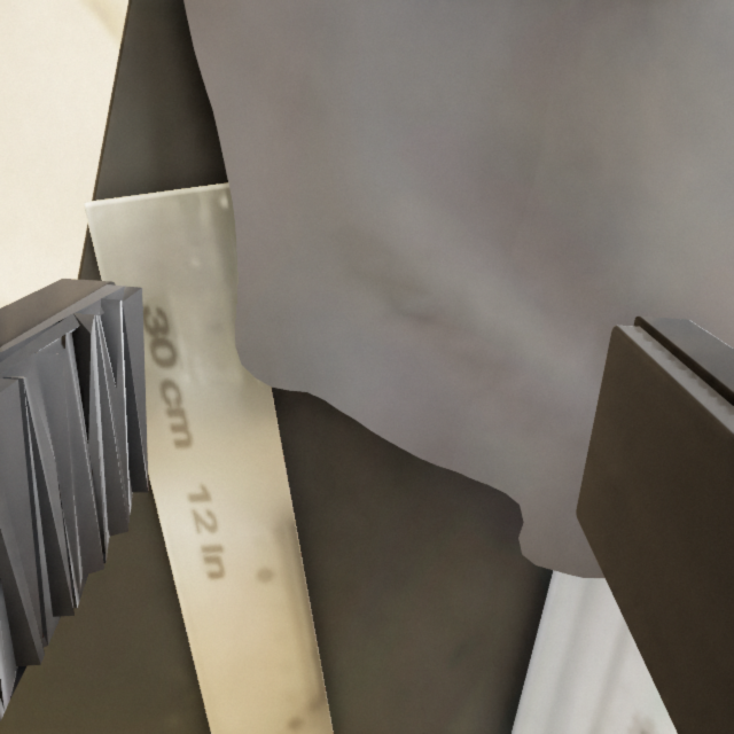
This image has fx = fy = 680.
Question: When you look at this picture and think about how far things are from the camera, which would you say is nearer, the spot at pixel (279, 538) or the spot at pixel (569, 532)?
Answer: The spot at pixel (569, 532).

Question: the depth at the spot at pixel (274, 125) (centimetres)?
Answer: 14.4 cm.

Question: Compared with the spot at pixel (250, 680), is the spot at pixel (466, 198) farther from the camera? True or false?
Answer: False.

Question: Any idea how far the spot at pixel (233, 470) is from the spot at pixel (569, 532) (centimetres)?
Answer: 9.1 cm.

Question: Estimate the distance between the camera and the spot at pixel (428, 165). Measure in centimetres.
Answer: 14.1 cm.

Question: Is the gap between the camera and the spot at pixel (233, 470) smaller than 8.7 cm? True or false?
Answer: False.

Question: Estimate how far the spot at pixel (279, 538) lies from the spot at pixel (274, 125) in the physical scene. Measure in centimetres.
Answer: 11.3 cm.

